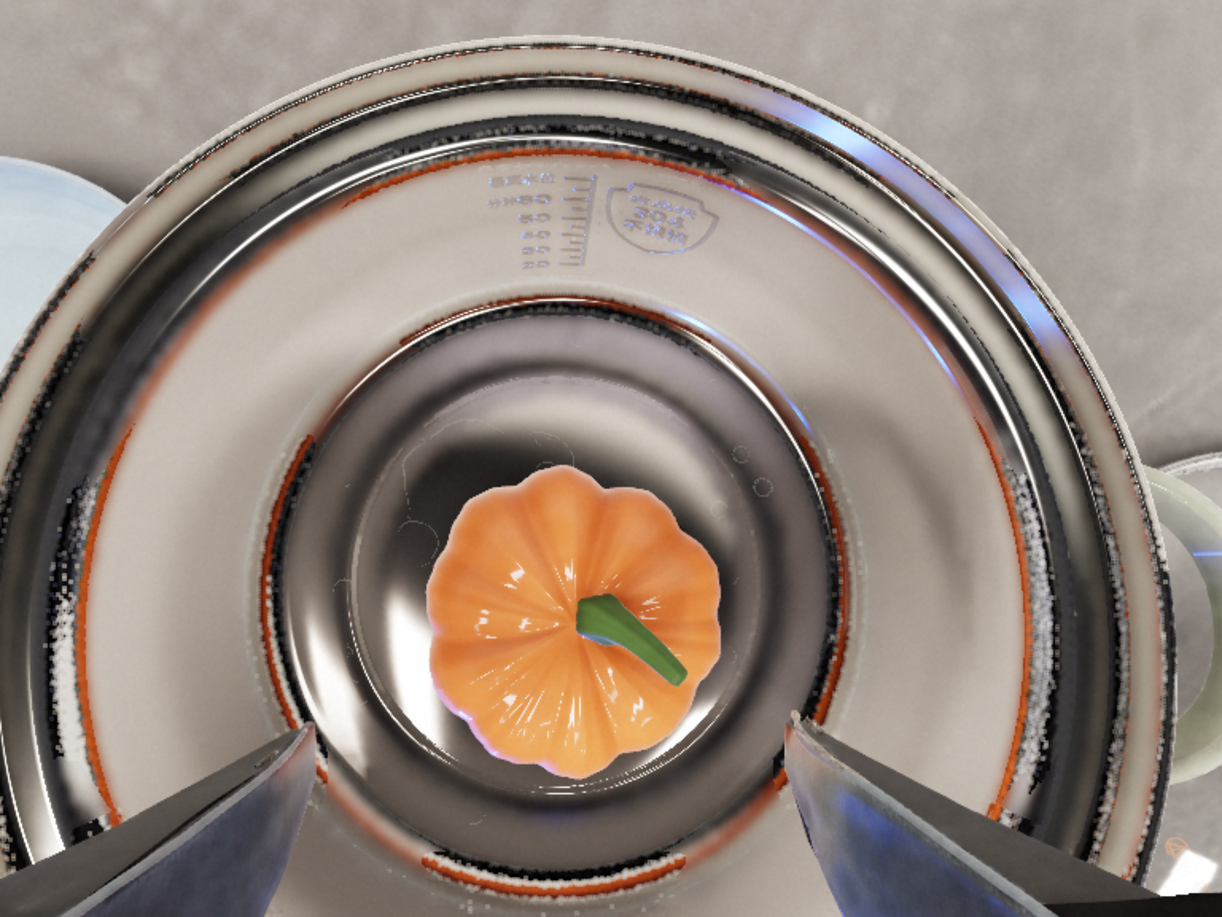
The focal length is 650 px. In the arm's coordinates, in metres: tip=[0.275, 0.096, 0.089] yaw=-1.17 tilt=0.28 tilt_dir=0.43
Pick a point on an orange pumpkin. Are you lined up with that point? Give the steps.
Orange pumpkin: pixel (557, 666)
Where the gripper would land: (547, 713)
Error right in the picture ≈ 0.002 m
Error up in the picture ≈ 0.010 m
Picture right, in the arm's axes = (cos(yaw), sin(yaw)) = (cos(-1.17), sin(-1.17)) = (0.390, -0.921)
Picture up, in the arm's axes = (-sin(yaw), cos(yaw)) = (0.921, 0.390)
Move = error right × picture right + error up × picture up = 0.002 × (0.390, -0.921) + 0.010 × (0.921, 0.390) = (0.010, 0.002) m
Target = tip + move = (0.275, 0.096) + (0.010, 0.002) = (0.285, 0.098) m
Distance to move = √(0.010² + 0.002²) = 0.010 m
Lined up (within 0.02 m)? 0.010 < 0.02, so yes
